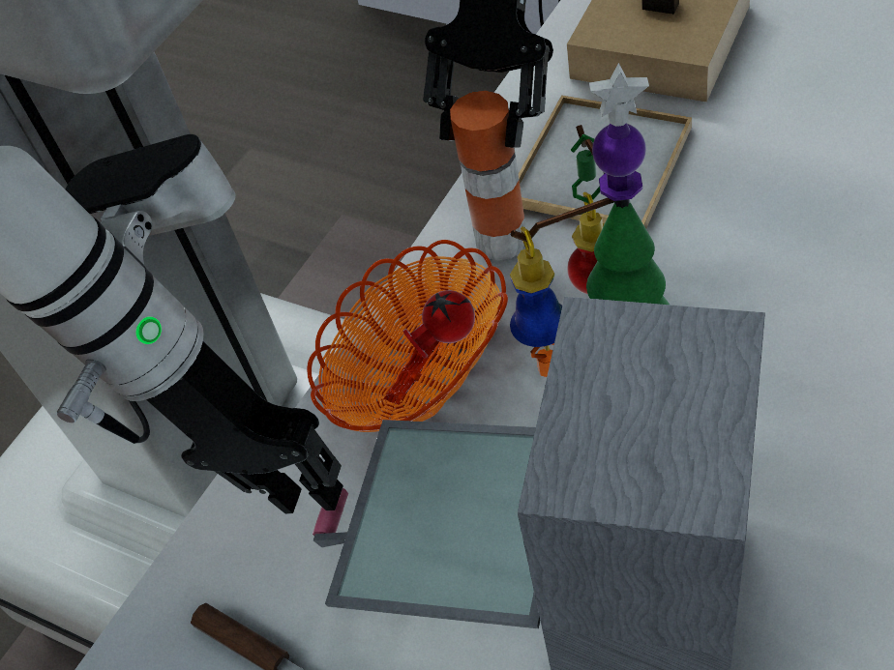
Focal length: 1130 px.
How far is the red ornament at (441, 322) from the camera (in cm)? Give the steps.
Physical span: about 5.4 cm
Edges: (416, 349), (467, 297)
Span in pixels = sqrt((467 - 416)^2 + (349 - 297)^2) = 73 px
Distance from the camera = focal length * physical span / span in pixels = 1130 * 5.4 / 73 = 83.6 cm
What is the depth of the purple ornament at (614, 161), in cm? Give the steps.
Physical span: about 2.8 cm
Edges: (596, 163), (643, 160)
Span in pixels = sqrt((643 - 596)^2 + (163 - 160)^2) = 47 px
Distance from the camera = focal length * physical span / span in pixels = 1130 * 2.8 / 47 = 67.3 cm
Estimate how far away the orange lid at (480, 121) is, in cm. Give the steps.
Physical span: about 5.7 cm
Edges: (476, 91), (487, 170)
Span in pixels = sqrt((487 - 476)^2 + (170 - 91)^2) = 80 px
Distance from the camera = focal length * physical span / span in pixels = 1130 * 5.7 / 80 = 80.5 cm
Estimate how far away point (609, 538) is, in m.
0.524
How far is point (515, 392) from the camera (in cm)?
83.0
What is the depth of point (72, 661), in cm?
156.1
